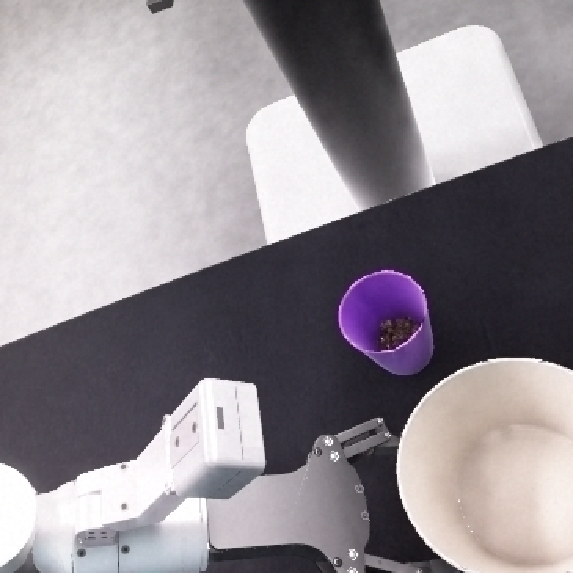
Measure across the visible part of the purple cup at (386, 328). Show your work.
True size ≈ 7.2 cm
Endpoints: (386, 271), (386, 368)
Size in the image = 368 - 271 = 97 px
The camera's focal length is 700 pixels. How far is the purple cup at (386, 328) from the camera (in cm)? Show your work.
Distance = focal length × true size / size in the image = 700 × 7.2 / 97 = 52.0 cm
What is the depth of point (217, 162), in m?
1.722
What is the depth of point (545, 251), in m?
0.552
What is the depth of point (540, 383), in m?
0.431
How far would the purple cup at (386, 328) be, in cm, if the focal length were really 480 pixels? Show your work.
Distance = focal length × true size / size in the image = 480 × 7.2 / 97 = 35.6 cm
